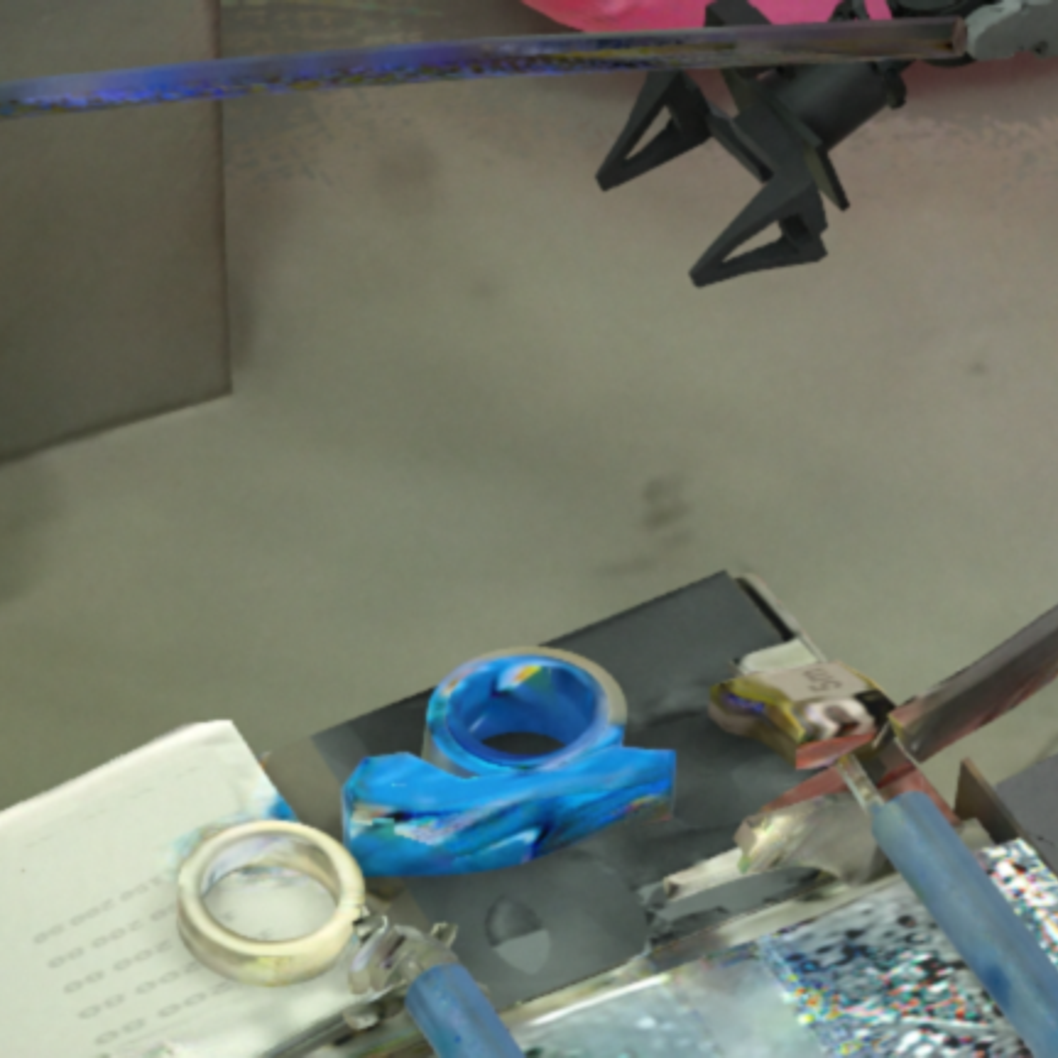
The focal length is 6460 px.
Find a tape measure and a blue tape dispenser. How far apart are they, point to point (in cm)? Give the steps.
Tape measure: pixel (824, 704), depth ≈ 354.6 cm
Blue tape dispenser: pixel (491, 809), depth ≈ 346.1 cm
Offset in the image plane ≈ 18.5 cm
Depth offset = 354.6 − 346.1 = 8.5 cm
Total distance = √(offset in the image plane² + depth offset²) = √(18.5² + 8.5²) = 20.4 cm
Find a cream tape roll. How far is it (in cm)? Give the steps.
Pixel: (290, 843)
Edges: (176, 903), (364, 903)
Size in the image = 364 − 176 = 188 px
True size ≈ 9.9 cm
Depth = focal length × true size / size in the image = 6460 × 9.9 / 188 = 340.2 cm
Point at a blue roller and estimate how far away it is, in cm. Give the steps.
Pixel: (442, 1005)
Edges: (431, 1043), (489, 1004)
Size in the image = √((489 − 431)² + (1043 − 1004)²) = 70 px
True size ≈ 3.6 cm
Depth = focal length × true size / size in the image = 6460 × 3.6 / 70 = 332.2 cm
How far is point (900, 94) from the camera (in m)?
3.66
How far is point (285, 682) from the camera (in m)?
4.63
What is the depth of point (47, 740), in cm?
457.3
